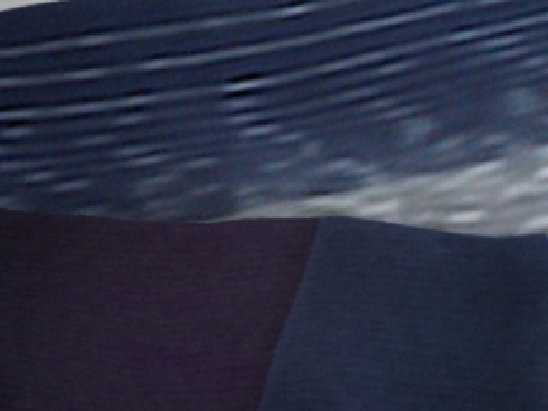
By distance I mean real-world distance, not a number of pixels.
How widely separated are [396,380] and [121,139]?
0.497 feet

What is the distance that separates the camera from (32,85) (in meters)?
0.460

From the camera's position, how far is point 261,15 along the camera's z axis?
1.563 feet

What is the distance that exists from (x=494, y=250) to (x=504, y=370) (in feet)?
0.161

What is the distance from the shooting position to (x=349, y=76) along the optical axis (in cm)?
45.5

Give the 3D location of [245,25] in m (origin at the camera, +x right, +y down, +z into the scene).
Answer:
(-0.011, -0.070, 0.474)

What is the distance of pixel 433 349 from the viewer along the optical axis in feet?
1.165

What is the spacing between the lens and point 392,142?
435 millimetres

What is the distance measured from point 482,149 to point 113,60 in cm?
14.5

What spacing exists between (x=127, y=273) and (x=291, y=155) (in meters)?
0.085

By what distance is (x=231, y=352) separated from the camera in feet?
1.181

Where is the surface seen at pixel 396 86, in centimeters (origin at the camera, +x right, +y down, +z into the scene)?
(4.6, -4.4, 44.9)

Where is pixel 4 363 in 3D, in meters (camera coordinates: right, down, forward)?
(-0.073, 0.043, 0.334)

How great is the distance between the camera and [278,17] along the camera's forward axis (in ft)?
1.561

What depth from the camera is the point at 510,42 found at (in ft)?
1.491

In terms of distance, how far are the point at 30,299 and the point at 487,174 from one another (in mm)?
161

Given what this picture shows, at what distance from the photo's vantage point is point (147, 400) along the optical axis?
0.341m
